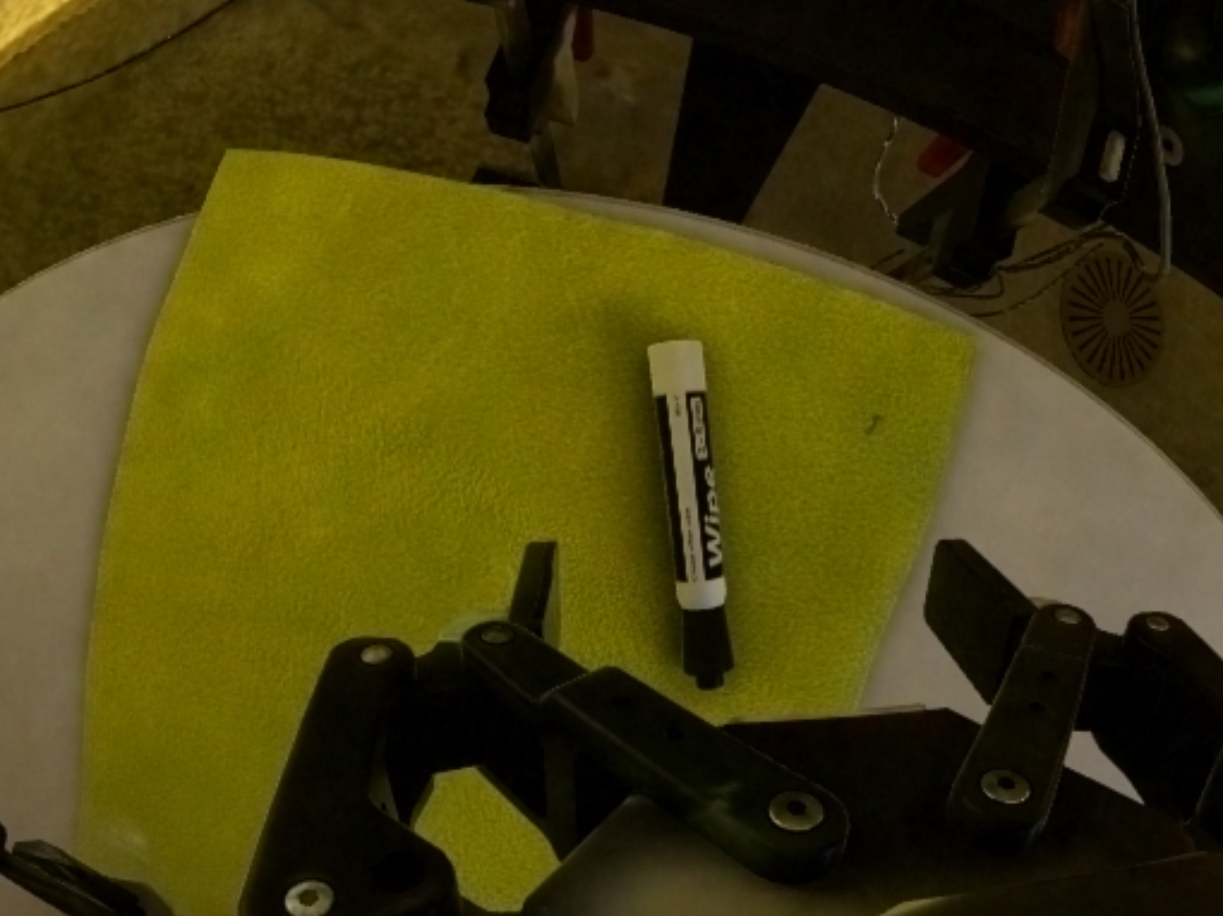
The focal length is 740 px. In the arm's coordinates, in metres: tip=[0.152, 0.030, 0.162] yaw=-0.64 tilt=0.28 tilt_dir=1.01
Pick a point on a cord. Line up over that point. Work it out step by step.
Cord: at (1157, 157)
Spot straight below the gripper: (708, 519)
Error right in the picture ≈ 0.180 m
Error up in the picture ≈ 0.144 m
Picture right, in the arm's axes = (cos(yaw), sin(yaw)) = (cos(-0.64), sin(-0.64)) = (0.802, -0.597)
Picture up, in the arm's axes = (-sin(yaw), cos(yaw)) = (0.597, 0.802)
Move = error right * picture right + error up * picture up = 0.180 * (0.802, -0.597) + 0.144 * (0.597, 0.802) = (0.230, 0.008) m
Target = tip + move = (0.152, 0.030) + (0.230, 0.008) = (0.382, 0.038) m
Distance to move = sqrt(0.230^2 + 0.008^2) = 0.230 m
Lined up before the move (within 0.02 m)? 0.230 >= 0.02, so no
